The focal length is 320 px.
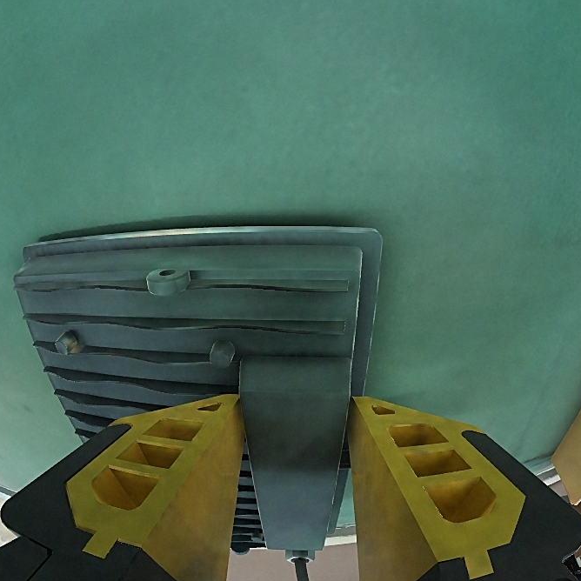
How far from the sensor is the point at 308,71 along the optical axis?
0.077 m

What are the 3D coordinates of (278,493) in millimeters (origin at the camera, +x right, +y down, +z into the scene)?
(-4, 71, 96)

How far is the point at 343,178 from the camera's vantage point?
0.301 feet

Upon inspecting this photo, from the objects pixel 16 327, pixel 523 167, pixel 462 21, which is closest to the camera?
pixel 462 21

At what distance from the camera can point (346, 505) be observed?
181 millimetres

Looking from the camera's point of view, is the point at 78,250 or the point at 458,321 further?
the point at 458,321

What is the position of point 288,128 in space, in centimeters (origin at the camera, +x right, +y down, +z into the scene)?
(-0.1, -4.8, 8.5)

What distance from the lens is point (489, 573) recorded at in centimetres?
2.1

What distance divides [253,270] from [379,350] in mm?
68

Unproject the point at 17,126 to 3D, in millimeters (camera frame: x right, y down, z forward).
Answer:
(-101, -62, 76)

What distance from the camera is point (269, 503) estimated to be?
0.324 feet

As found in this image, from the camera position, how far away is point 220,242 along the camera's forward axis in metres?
0.087

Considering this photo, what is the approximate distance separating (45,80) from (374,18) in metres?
0.110

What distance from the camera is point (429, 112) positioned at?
8.2 cm

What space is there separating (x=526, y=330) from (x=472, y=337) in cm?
3.2

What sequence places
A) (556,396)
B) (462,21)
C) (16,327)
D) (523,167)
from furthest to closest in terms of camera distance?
1. (556,396)
2. (16,327)
3. (523,167)
4. (462,21)

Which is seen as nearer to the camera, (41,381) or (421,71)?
(421,71)

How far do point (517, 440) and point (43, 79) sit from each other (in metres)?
0.311

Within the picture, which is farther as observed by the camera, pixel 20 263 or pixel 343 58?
pixel 20 263

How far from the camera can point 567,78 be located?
69 mm

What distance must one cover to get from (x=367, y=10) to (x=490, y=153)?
61 millimetres

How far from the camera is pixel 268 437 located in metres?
0.083

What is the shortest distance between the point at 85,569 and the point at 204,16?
123 mm
